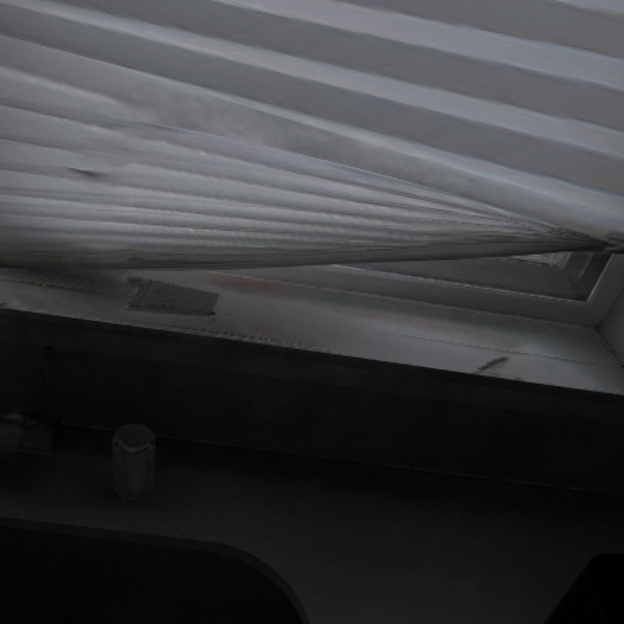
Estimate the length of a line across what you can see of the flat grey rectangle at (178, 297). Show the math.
Physical size ≈ 8.1 cm
Opposite edges: (134, 294), (216, 301)
Apparent size = √((216 − 134)² + (301 − 294)²) = 82 px
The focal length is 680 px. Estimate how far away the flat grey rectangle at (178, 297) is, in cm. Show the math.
Distance from the camera = focal length × physical size ÷ apparent size = 680 × 8.1 ÷ 82 = 67.2 cm
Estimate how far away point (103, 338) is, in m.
0.69
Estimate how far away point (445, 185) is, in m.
0.60
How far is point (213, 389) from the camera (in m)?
0.72
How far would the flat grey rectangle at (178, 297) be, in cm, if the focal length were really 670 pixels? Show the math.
Distance from the camera = focal length × physical size ÷ apparent size = 670 × 8.1 ÷ 82 = 66.2 cm
